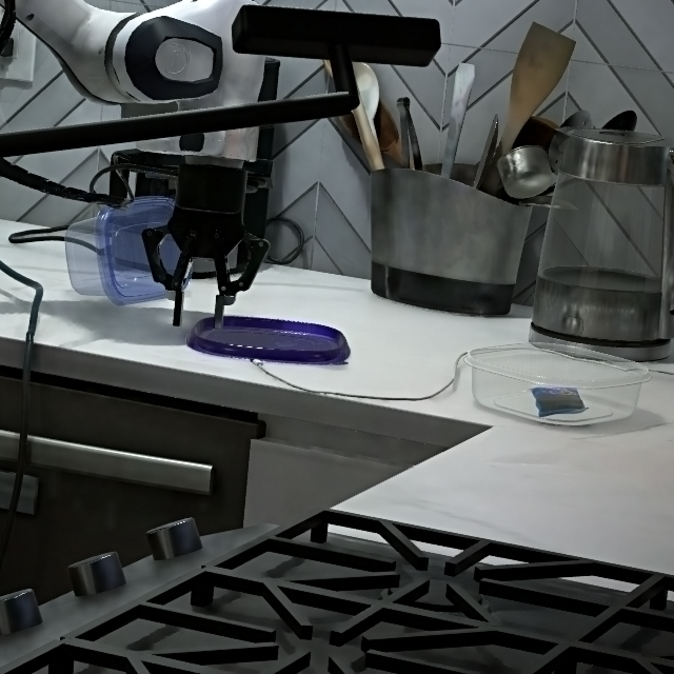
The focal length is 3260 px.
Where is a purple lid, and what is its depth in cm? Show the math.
Position in the image: (315, 340)
Edges: (188, 333), (349, 347)
Size in the image = sqrt((349 - 188)**2 + (347 - 333)**2) = 162 px
Real size ~ 17.1 cm
Depth = focal length * real size / size in the image = 3260 * 17.1 / 162 = 344.1 cm
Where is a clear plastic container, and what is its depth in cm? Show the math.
Position in the image: (582, 399)
Edges: (471, 371), (639, 395)
Size in the image = sqrt((639 - 471)**2 + (395 - 371)**2) = 170 px
Real size ~ 16.8 cm
Depth = focal length * real size / size in the image = 3260 * 16.8 / 170 = 322.2 cm
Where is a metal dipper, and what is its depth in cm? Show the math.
Position in the image: (524, 179)
Edges: (499, 173), (550, 170)
Size in the image = sqrt((550 - 499)**2 + (173 - 170)**2) = 51 px
Real size ~ 5.8 cm
Depth = focal length * real size / size in the image = 3260 * 5.8 / 51 = 370.7 cm
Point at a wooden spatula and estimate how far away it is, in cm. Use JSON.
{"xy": [533, 85], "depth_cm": 370.5}
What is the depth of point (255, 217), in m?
3.88
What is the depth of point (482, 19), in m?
3.81
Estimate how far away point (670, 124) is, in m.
3.72
